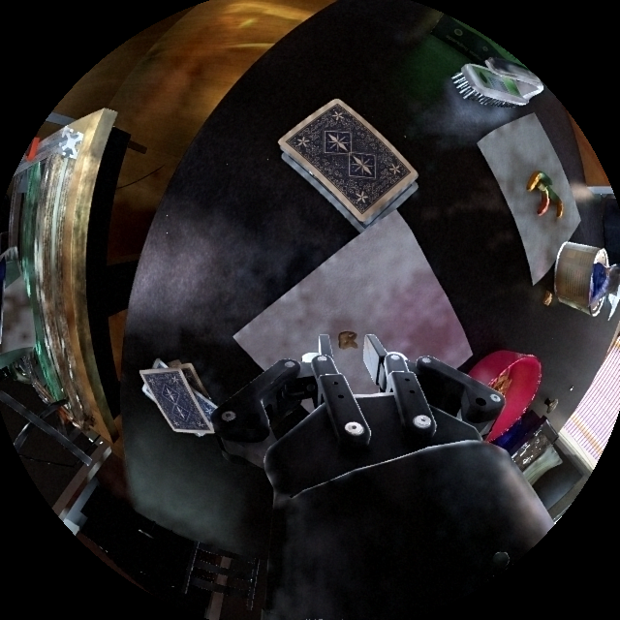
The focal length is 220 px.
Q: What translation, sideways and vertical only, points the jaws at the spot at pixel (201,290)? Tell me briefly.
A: Move the gripper 0.12 m left and 0.04 m up.
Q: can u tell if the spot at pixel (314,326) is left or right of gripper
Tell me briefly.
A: From what I can see, left.
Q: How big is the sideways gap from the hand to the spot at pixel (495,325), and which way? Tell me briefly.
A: It comes to 0.17 m right.
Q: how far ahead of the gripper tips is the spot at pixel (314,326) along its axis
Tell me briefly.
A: I'd say 0.01 m.
